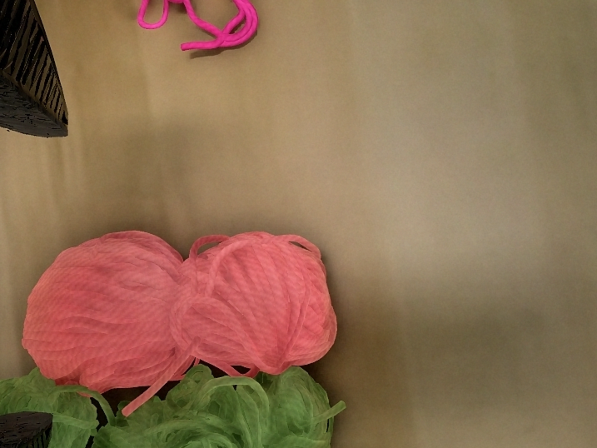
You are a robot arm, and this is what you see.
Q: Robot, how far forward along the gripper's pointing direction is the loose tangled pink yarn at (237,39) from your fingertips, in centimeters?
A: 6.8 cm
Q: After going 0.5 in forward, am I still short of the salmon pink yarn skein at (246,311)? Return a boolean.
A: true
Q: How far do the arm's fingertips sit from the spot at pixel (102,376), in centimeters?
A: 4.7 cm
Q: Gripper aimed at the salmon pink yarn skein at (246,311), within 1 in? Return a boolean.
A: false
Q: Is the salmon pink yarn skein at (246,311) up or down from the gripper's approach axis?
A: down
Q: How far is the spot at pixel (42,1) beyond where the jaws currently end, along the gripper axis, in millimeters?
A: 66 mm
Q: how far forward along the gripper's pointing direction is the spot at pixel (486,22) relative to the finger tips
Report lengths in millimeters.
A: 80 mm
